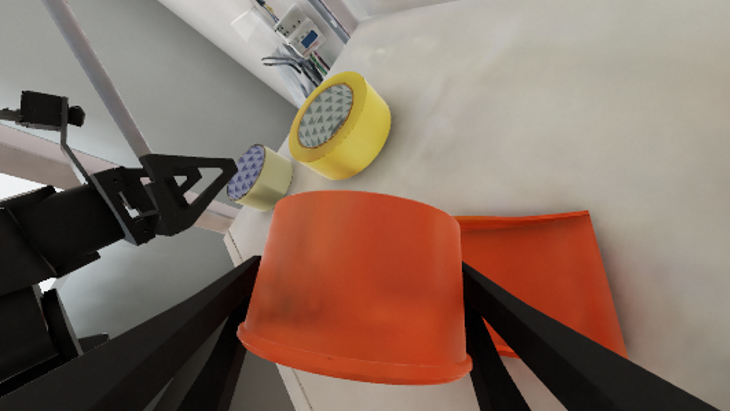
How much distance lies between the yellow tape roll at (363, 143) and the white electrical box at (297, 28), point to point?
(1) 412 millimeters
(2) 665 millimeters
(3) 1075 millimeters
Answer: (1)
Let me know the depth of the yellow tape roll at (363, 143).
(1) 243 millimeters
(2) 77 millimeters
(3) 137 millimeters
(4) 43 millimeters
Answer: (1)
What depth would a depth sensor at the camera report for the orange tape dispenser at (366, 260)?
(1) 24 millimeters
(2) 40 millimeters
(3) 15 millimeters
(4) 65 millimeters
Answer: (4)
